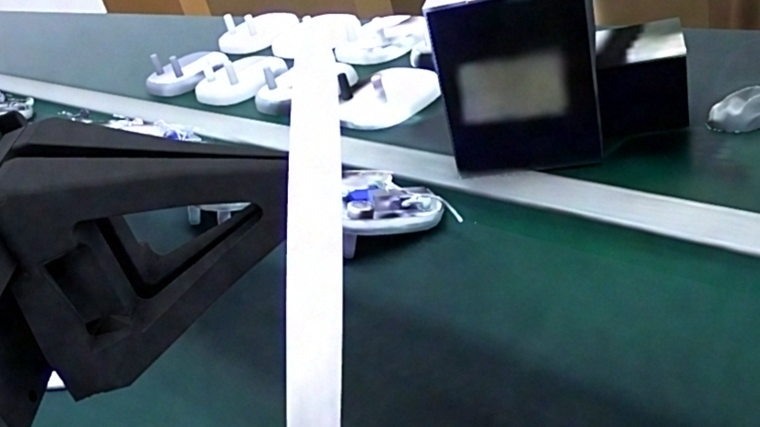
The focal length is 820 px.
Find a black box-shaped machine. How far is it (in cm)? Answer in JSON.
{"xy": [524, 25], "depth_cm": 58.9}
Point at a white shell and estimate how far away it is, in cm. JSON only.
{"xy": [374, 106], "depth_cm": 82.3}
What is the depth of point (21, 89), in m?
1.36
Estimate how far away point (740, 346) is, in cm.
47.1
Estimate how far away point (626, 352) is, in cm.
49.3
